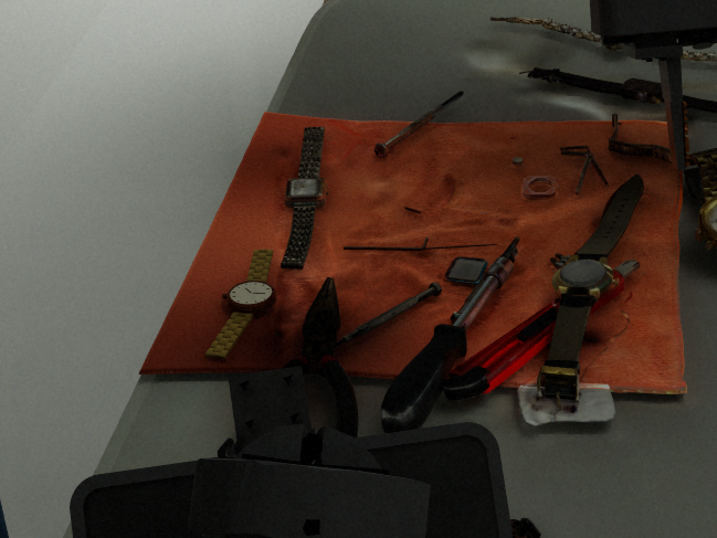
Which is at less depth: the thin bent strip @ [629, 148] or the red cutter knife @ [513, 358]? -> The red cutter knife
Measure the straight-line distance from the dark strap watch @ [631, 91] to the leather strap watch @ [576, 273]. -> 25.1 centimeters
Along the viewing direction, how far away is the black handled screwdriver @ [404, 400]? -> 89.9 centimeters
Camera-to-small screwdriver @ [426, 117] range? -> 117.8 centimeters
